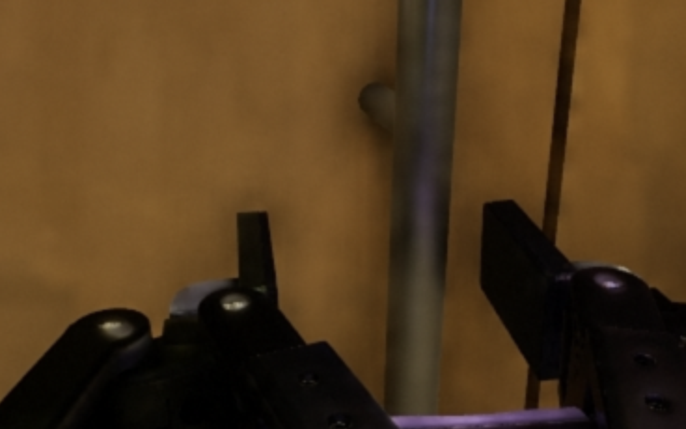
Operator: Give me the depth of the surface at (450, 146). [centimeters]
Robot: 14.9
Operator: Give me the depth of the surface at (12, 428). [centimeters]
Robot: 9.1
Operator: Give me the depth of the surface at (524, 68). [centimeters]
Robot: 18.7
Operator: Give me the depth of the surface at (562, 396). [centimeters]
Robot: 13.4
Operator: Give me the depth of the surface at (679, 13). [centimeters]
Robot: 19.4
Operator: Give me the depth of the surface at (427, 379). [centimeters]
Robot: 16.7
